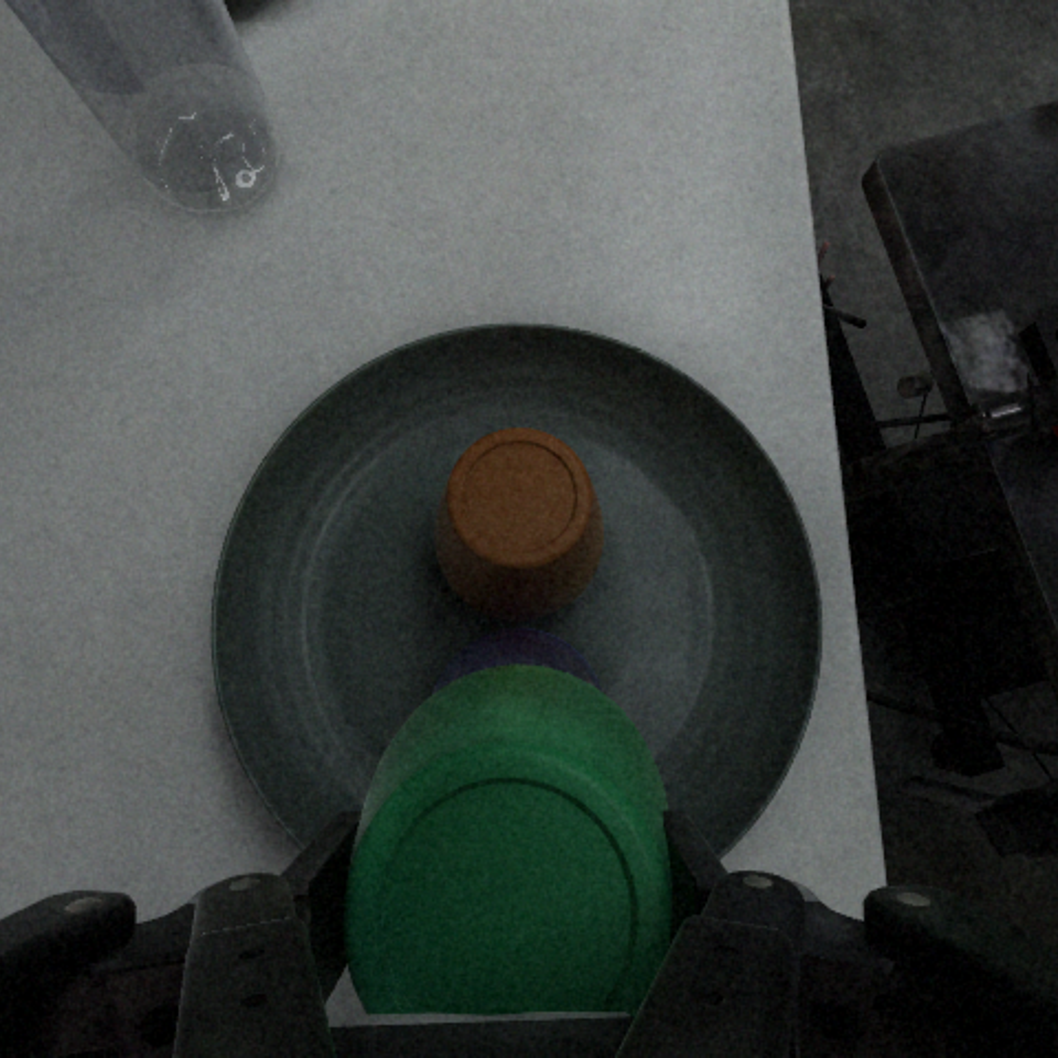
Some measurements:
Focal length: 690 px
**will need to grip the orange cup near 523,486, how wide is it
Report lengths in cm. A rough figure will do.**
About 7 cm, judging by the image.

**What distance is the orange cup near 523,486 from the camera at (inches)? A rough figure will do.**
I'd say 10 in.

